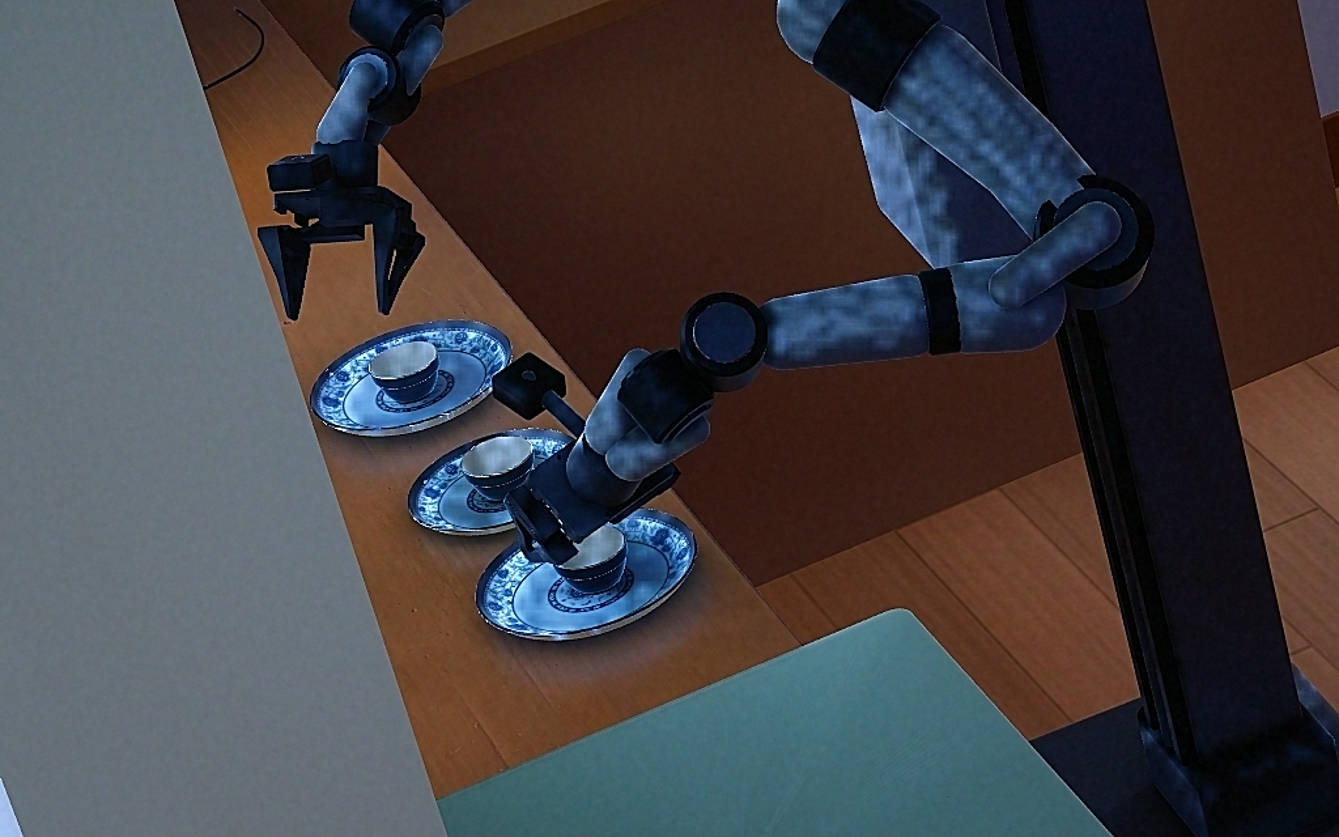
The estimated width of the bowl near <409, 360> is 0.2ft.
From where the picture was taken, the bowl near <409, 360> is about 13.5ft away.
